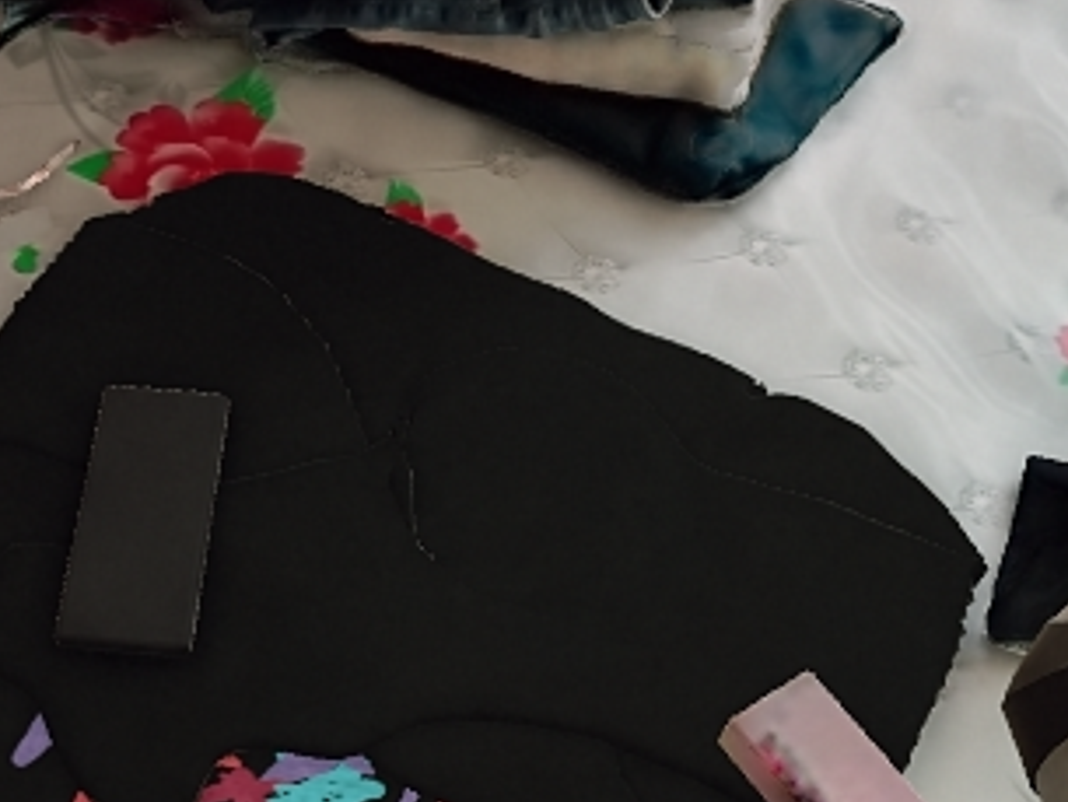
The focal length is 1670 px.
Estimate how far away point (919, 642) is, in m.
0.890
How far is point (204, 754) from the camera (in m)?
0.840
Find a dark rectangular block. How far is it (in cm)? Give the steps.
Location: (173, 453)
Opposite edges: (80, 510), (209, 530)
Span in pixels = sqrt((209 - 80)^2 + (530 - 510)^2) = 131 px
Real span ≈ 7.1 cm
Depth = focal length * real span / span in pixels = 1670 * 7.1 / 131 = 90.5 cm
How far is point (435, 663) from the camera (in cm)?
87.0
